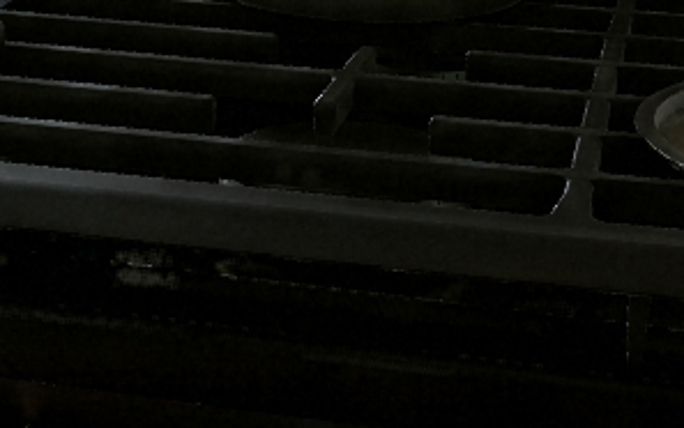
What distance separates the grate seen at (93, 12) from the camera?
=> 841 millimetres.
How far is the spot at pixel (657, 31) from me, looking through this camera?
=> 839 millimetres.
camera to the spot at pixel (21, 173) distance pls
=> 592 millimetres.
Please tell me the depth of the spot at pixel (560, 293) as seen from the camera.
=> 677 millimetres.
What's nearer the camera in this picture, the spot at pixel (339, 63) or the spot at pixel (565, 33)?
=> The spot at pixel (565, 33).
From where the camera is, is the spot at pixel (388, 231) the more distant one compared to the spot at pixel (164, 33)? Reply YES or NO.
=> NO.
